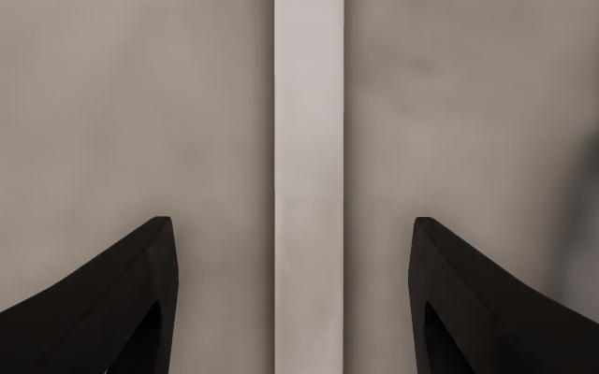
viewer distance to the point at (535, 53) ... 0.137 meters
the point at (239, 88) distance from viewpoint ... 0.137 meters
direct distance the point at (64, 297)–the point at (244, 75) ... 0.074 meters
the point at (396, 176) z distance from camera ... 0.138 meters
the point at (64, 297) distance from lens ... 0.074 meters
